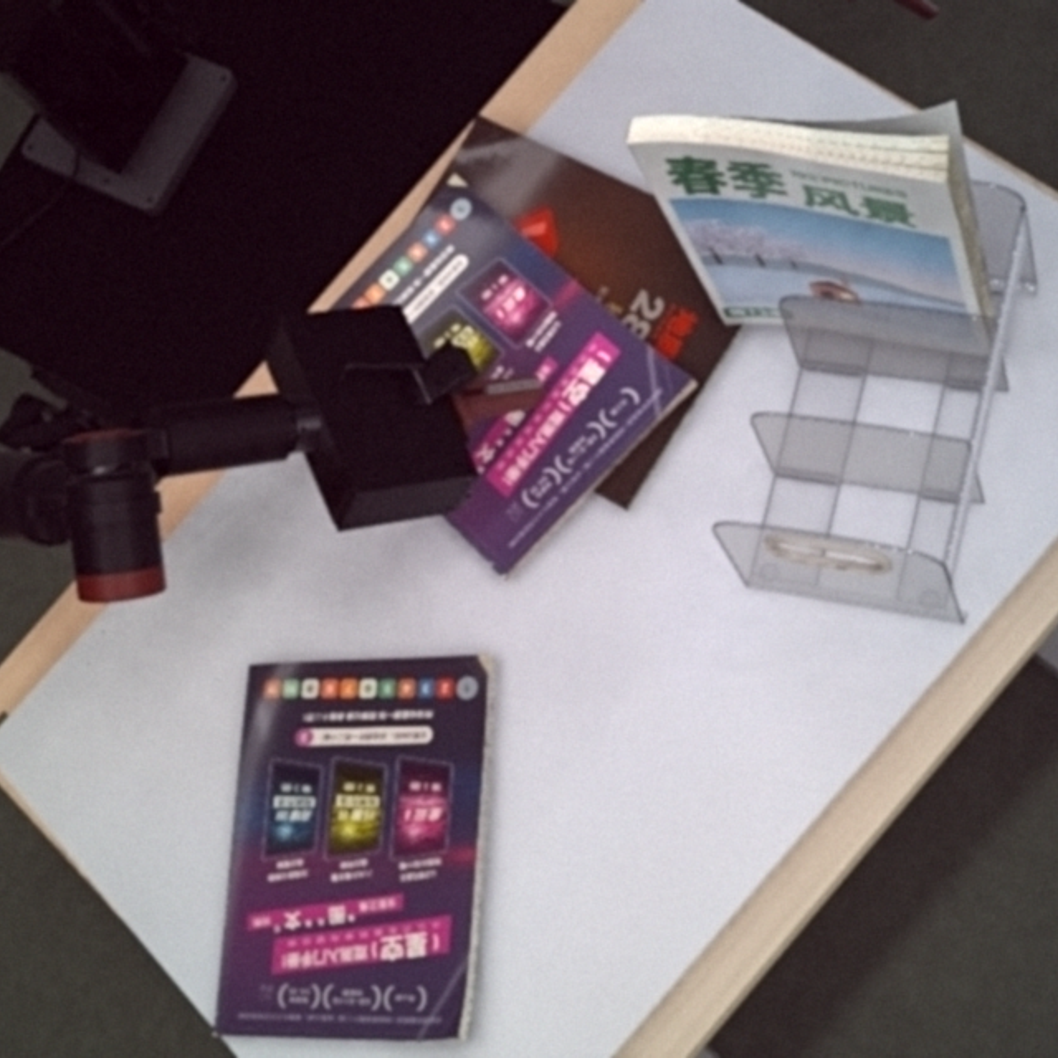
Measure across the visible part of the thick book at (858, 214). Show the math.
True span ≈ 18.8 cm
Endpoints: (671, 223), (975, 209)
Span in the image = √((975 − 671)² + (223 − 209)²) = 304 px
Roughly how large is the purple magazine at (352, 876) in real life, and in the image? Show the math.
True span ≈ 25.5 cm
Endpoints: (341, 1039), (368, 659)
Span in the image = √((368 − 341)² + (1039 − 659)²) = 381 px
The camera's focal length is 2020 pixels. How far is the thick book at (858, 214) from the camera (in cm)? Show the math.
Depth = focal length × true span / span in the image = 2020 × 18.8 / 304 = 124.9 cm
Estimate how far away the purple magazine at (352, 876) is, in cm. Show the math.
Depth = focal length × true span / span in the image = 2020 × 25.5 / 381 = 135.2 cm
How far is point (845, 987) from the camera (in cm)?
189.6
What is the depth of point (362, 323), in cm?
130.8
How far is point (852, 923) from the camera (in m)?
1.913
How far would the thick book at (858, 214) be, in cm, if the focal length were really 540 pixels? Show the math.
Depth = focal length × true span / span in the image = 540 × 18.8 / 304 = 33.4 cm
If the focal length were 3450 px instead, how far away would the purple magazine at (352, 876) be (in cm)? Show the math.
Depth = focal length × true span / span in the image = 3450 × 25.5 / 381 = 230.9 cm
